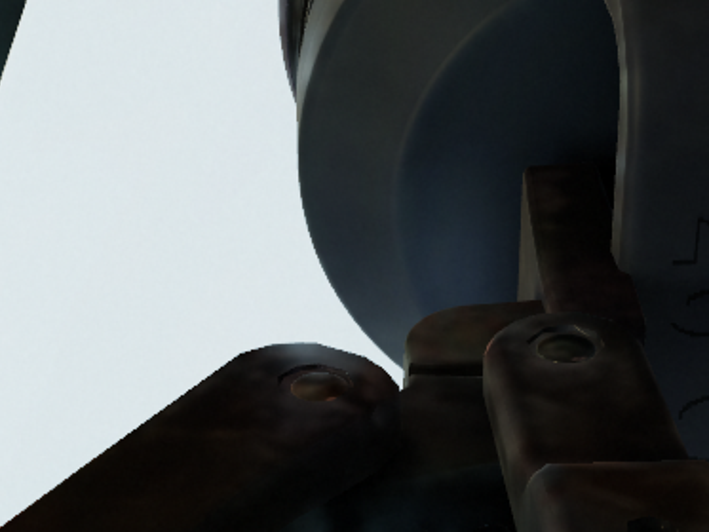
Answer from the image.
How much distance separates the camera from the point at x=251, y=29? Report lengths in m. Answer in JSON.
Answer:
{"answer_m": 0.44}
How much distance separates the camera from the point at x=561, y=135? Report lengths in m. Answer in JSON.
Answer:
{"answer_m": 0.17}
How much distance separates the camera from the point at x=702, y=208? Report lengths in m. Answer in JSON.
Answer:
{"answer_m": 0.14}
How much distance separates the camera from the point at x=177, y=42? Report lengths in m. Answer in JSON.
Answer:
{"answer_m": 0.44}
How much distance separates the camera from the point at x=134, y=236? Report lengths in m. Answer in JSON.
Answer:
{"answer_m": 0.47}
